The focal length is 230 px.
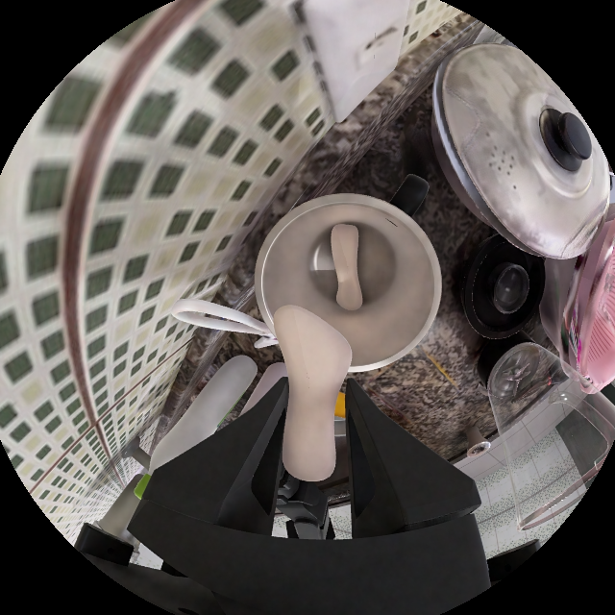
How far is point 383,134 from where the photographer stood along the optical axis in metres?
0.185

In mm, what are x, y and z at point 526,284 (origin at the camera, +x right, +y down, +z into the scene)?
(247, -25, 176)

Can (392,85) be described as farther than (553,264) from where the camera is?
No

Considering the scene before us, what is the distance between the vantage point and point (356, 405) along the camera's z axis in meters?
0.076

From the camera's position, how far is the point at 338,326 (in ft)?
0.716

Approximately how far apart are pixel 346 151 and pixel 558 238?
0.642 ft

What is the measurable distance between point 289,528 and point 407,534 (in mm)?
568

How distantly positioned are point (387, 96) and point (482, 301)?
22.8 centimetres

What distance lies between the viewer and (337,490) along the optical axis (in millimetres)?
447

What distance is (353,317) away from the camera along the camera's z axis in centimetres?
23.3

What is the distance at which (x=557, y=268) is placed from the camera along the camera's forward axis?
148mm

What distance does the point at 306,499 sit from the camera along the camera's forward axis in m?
0.268

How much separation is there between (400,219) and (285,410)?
0.121 meters

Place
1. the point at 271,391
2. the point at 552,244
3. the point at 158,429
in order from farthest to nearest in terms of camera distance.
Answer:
the point at 158,429 → the point at 552,244 → the point at 271,391

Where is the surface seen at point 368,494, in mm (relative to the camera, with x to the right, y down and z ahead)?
(24, 73, 67)

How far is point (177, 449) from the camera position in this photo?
0.166 meters

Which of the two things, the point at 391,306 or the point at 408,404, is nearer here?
the point at 391,306

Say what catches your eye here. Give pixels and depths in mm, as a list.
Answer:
- silver cookware [506, 155]: 96 mm
- clear container [533, 416]: 116 mm
- white squeegee [184, 304]: 132 mm
